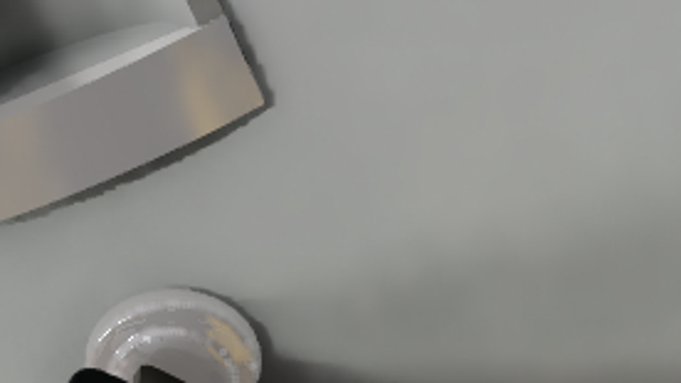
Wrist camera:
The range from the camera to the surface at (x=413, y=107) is 9.2 cm.
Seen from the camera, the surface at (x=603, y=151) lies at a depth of 9.7 cm.
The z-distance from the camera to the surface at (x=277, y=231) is 9.7 cm.
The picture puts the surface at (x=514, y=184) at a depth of 9.7 cm.
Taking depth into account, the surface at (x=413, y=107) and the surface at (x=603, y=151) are 1.9 cm apart.
